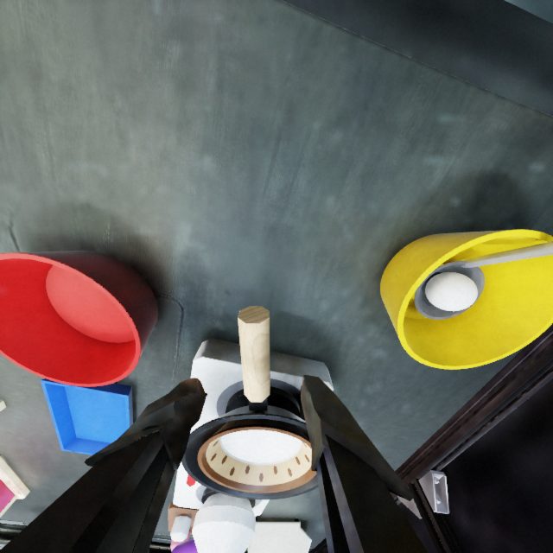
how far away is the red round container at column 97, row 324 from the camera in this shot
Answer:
0.175 meters
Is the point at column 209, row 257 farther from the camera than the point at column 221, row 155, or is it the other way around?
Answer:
the point at column 209, row 257
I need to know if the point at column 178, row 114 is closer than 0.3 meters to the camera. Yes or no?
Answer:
yes
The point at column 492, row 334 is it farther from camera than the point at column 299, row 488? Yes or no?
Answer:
no
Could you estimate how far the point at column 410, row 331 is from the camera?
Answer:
0.153 meters
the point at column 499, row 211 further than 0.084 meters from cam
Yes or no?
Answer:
yes
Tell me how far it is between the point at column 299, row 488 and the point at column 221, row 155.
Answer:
0.278 meters
